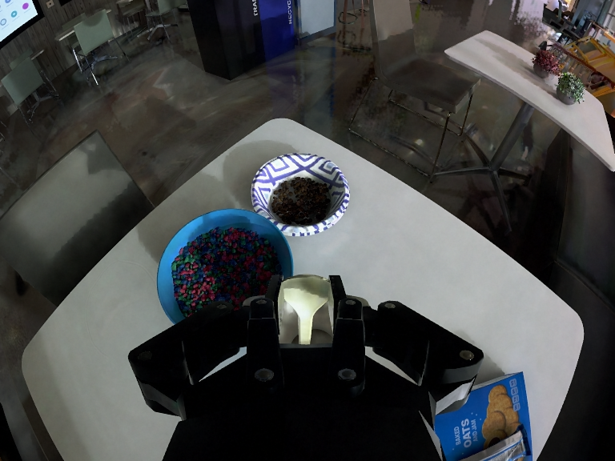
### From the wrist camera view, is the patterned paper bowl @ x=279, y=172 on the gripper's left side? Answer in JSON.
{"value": true}

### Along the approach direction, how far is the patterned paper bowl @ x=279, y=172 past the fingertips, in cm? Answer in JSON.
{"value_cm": 29.8}

